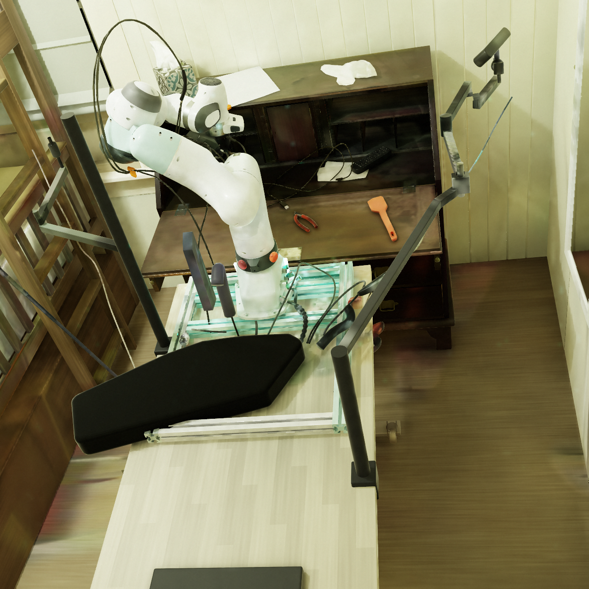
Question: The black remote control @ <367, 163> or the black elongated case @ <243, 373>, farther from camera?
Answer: black remote control

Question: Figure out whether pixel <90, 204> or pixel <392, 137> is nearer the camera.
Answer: pixel <392, 137>

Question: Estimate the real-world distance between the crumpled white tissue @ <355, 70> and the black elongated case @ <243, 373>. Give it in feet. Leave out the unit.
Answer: 4.1

